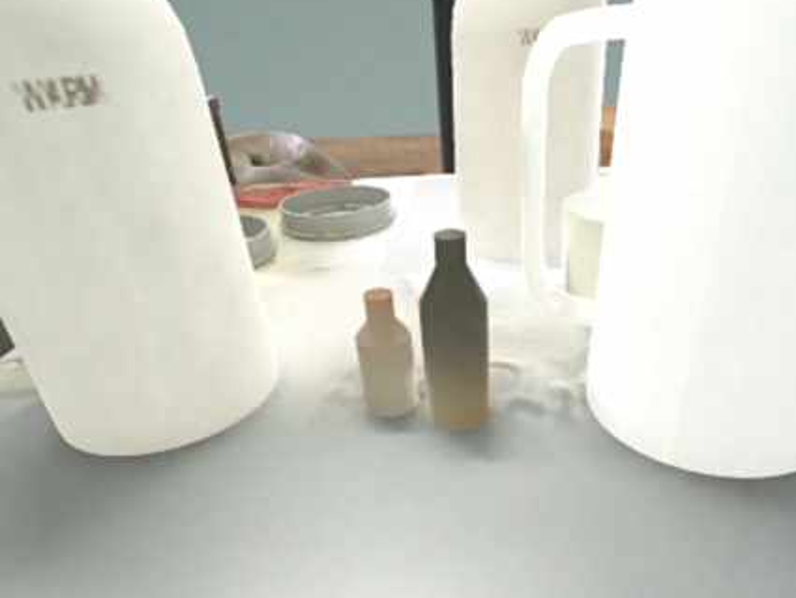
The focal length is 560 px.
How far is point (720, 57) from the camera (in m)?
0.193
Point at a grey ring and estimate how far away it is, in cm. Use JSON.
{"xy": [336, 209], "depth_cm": 66.9}
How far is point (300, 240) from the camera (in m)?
0.596
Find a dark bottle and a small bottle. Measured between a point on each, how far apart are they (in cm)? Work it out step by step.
Dark bottle: pixel (463, 368), depth ≈ 29.0 cm
Small bottle: pixel (390, 332), depth ≈ 30.3 cm
Difference across the image ≈ 4.4 cm
Depth difference = 30.3 − 29.0 = 1.3 cm
Distance = √(difference across the image² + depth difference²) = √(4.4² + 1.3²) = 4.6 cm
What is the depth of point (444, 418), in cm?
30.9
